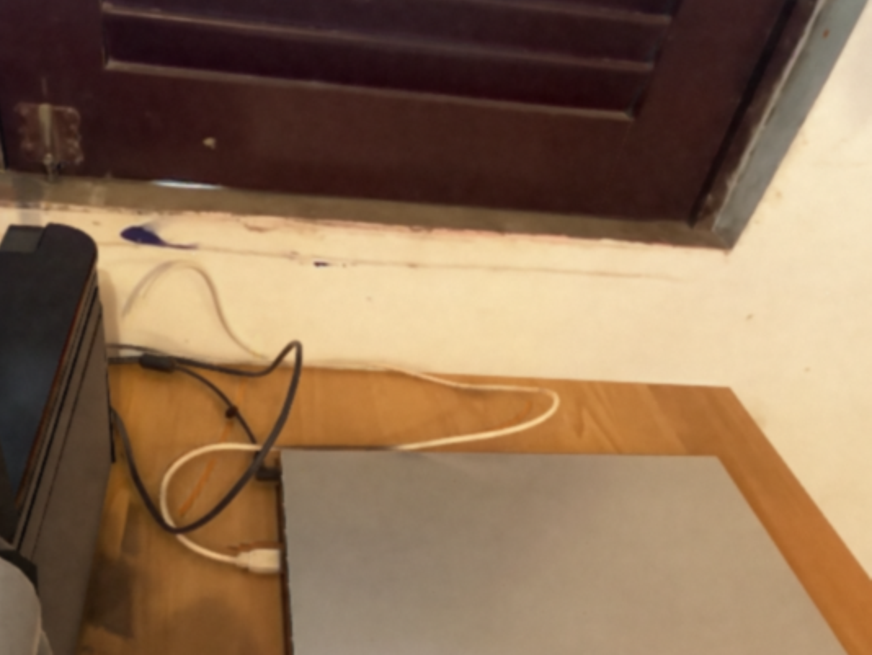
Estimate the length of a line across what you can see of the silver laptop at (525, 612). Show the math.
Actual size ≈ 36.3 cm
Endpoints: (290, 612), (819, 612)
Apparent size = 819 - 290 = 529 px
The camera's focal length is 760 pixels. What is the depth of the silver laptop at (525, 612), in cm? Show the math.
Distance from the camera = focal length * actual size / apparent size = 760 * 36.3 / 529 = 52.2 cm
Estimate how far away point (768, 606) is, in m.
0.52
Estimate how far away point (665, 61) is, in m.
0.59
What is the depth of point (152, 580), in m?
0.50
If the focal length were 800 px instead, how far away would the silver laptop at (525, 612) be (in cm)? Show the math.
Distance from the camera = focal length * actual size / apparent size = 800 * 36.3 / 529 = 54.9 cm
